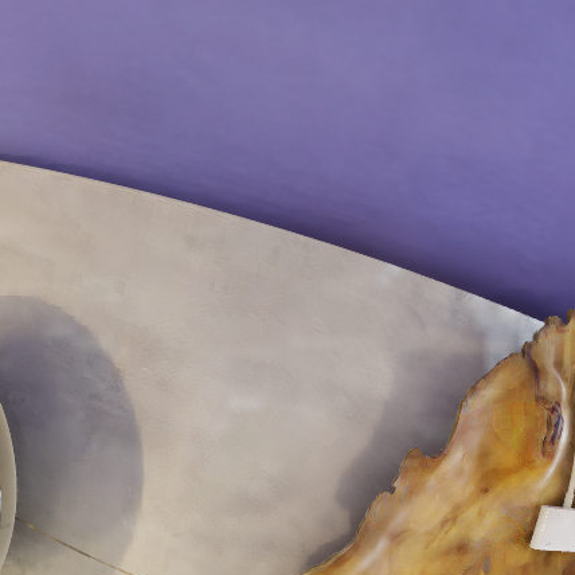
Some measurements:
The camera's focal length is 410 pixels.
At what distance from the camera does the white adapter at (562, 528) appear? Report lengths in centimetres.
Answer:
17.5
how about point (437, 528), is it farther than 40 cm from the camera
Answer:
No.
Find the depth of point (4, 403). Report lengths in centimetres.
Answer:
20.0
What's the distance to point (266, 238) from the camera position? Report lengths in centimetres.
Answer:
25.5
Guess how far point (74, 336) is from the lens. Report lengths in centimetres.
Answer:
22.0
